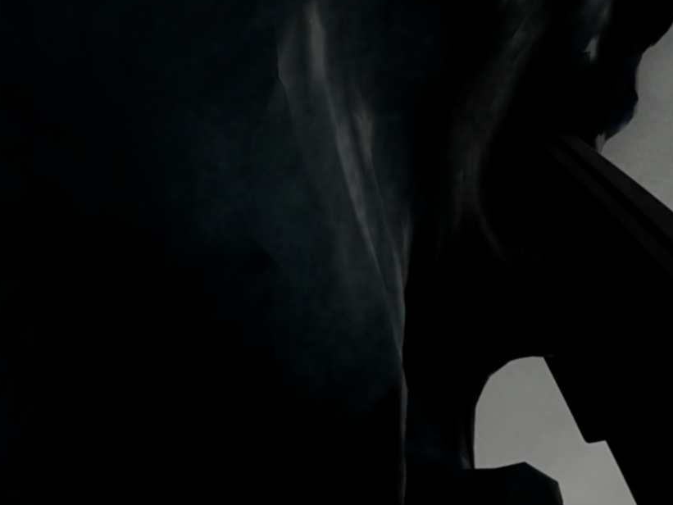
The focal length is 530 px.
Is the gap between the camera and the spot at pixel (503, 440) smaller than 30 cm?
yep
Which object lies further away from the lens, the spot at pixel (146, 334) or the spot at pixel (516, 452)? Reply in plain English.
Of the spot at pixel (146, 334) and the spot at pixel (516, 452), the camera is farther from the spot at pixel (516, 452).
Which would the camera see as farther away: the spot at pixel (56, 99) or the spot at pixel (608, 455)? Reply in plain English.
From the camera's viewpoint, the farther of the spot at pixel (56, 99) and the spot at pixel (608, 455) is the spot at pixel (608, 455).
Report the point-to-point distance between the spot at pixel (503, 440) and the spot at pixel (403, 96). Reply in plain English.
The distance from the spot at pixel (503, 440) to the spot at pixel (403, 96) is 14.7 cm.
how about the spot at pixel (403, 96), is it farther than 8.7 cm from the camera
nope
